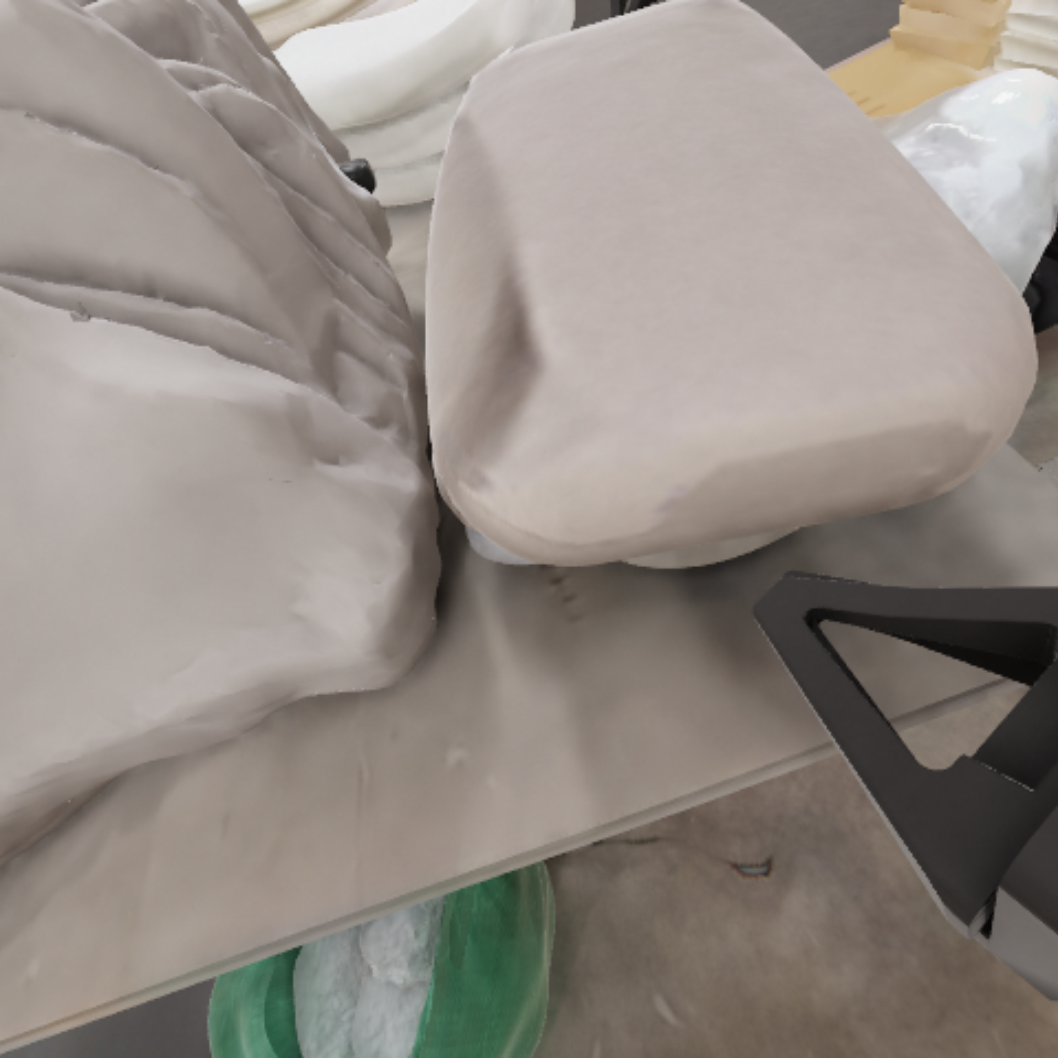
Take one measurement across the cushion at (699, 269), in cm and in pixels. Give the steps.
Physical size ≈ 19.9 cm
Edge pixels: (425, 320), (961, 222)
Size in the image = √((961 - 425)² + (320 - 222)²) = 545 px
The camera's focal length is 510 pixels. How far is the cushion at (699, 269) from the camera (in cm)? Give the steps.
Distance = focal length · physical size / size in the image = 510 · 19.9 / 545 = 18.6 cm
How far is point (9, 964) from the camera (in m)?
0.311
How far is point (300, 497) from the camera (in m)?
0.233
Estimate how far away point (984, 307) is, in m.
0.155
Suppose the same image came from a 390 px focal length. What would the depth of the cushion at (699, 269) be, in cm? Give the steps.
Distance = focal length · physical size / size in the image = 390 · 19.9 / 545 = 14.2 cm
